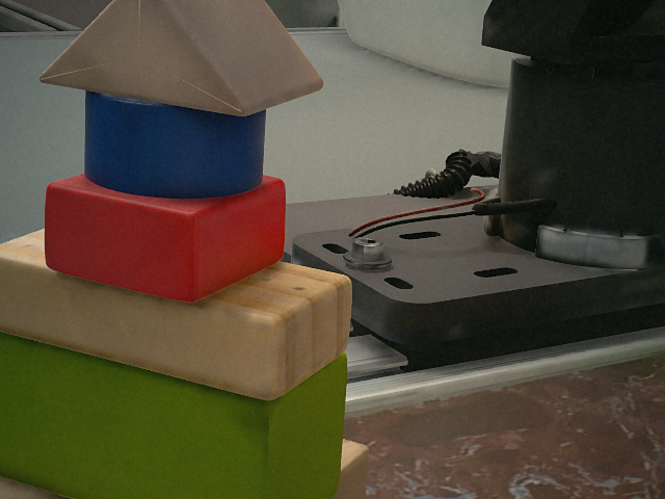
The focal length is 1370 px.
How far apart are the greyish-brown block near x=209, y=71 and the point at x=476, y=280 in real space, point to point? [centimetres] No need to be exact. 21
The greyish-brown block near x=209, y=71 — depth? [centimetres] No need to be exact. 21
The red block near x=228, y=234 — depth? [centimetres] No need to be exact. 23
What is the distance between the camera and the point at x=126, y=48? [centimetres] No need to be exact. 22
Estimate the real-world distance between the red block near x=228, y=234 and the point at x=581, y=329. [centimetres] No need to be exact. 23
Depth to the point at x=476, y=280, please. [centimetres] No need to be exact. 41
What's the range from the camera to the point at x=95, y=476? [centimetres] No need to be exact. 24
